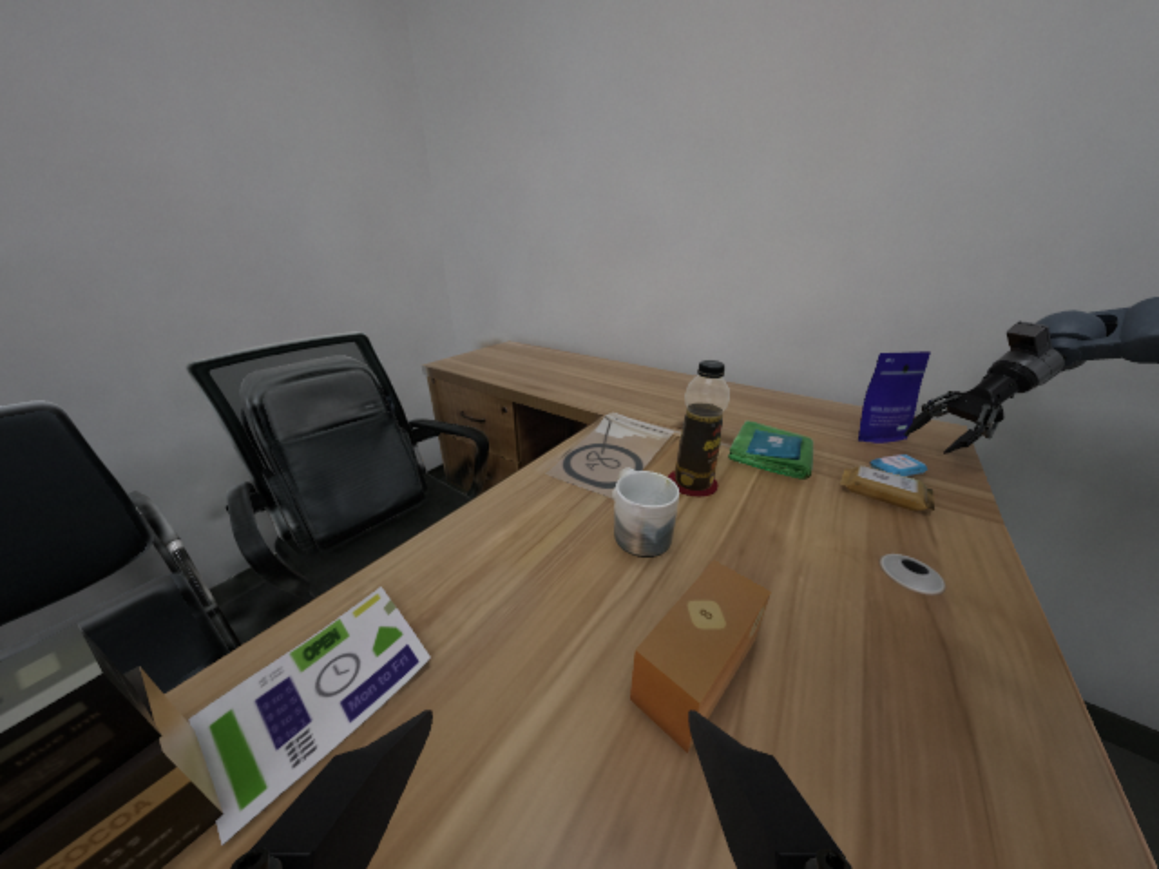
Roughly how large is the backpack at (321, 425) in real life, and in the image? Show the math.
True span ≈ 48.3 cm
Edge pixels: (292, 364), (370, 528)
Apparent span = √((370 − 292)² + (528 − 364)²) = 182 px
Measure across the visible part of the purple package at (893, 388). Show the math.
True span ≈ 20.0 cm
Edge pixels: (880, 443), (903, 353)
Apparent span = √((903 − 880)² + (443 − 353)²) = 93 px
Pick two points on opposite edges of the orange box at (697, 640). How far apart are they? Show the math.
True span ≈ 16.7 cm
Edge pixels: (651, 718), (738, 574)
Apparent span = √((738 − 651)² + (718 − 574)²) = 168 px
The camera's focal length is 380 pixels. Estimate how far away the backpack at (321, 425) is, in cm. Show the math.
Depth = focal length × true span / apparent span = 380 × 48.3 / 182 = 100.8 cm
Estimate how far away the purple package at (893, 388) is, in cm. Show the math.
Depth = focal length × true span / apparent span = 380 × 20.0 / 93 = 81.7 cm
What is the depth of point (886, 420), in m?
0.850
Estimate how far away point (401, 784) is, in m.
0.105
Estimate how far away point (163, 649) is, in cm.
82.1
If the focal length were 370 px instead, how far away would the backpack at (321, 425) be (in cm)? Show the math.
Depth = focal length × true span / apparent span = 370 × 48.3 / 182 = 98.2 cm
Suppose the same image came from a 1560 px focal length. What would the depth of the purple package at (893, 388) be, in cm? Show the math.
Depth = focal length × true span / apparent span = 1560 × 20.0 / 93 = 335.5 cm
